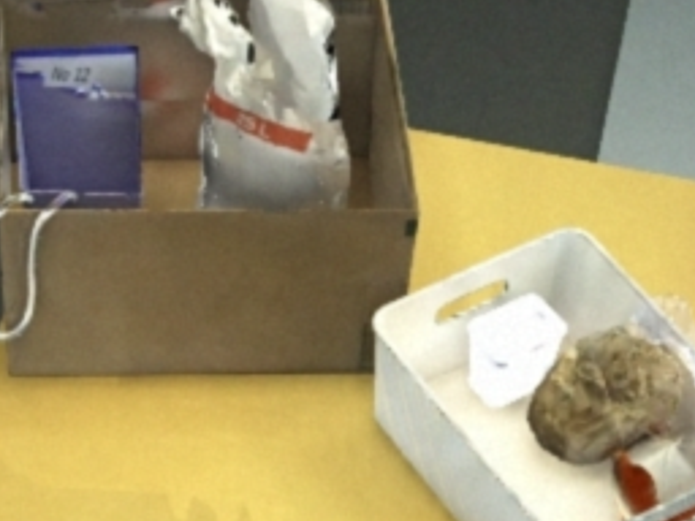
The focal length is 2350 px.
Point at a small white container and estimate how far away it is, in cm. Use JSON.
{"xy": [500, 378], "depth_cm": 266.9}
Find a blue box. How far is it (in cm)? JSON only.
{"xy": [74, 145], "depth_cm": 278.1}
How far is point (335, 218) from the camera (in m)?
2.55
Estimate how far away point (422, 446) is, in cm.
261.5
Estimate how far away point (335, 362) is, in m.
2.73
